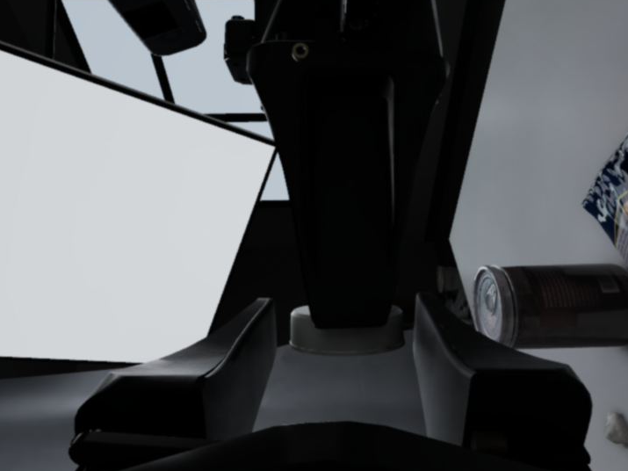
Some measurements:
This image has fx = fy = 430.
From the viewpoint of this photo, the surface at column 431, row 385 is 11.6cm away.
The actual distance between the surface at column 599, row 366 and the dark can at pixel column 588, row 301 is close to 11.0cm.
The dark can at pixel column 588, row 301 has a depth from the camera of 32.8cm.
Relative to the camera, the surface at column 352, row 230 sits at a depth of 12.1cm.
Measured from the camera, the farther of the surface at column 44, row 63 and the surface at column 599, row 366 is the surface at column 44, row 63.
